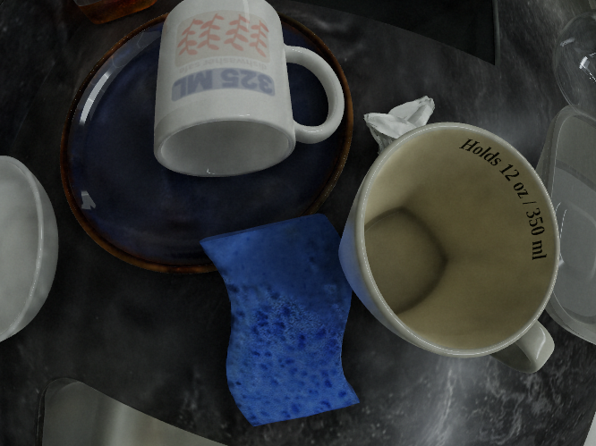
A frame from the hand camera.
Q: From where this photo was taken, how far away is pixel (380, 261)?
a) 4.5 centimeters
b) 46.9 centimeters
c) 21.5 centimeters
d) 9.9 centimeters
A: c) 21.5 centimeters
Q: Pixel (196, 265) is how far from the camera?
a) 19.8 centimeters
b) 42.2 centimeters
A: a) 19.8 centimeters
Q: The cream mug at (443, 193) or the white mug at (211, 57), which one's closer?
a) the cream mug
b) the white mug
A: b) the white mug
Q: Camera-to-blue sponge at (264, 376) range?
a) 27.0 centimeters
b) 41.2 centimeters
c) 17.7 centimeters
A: c) 17.7 centimeters
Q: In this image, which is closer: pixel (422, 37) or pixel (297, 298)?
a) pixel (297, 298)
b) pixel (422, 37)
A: a) pixel (297, 298)
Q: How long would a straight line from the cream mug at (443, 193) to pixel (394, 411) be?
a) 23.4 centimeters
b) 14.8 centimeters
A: b) 14.8 centimeters
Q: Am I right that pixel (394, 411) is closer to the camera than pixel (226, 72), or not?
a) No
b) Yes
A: a) No
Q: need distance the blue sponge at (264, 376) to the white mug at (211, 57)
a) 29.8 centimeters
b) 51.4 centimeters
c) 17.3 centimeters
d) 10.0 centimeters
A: c) 17.3 centimeters
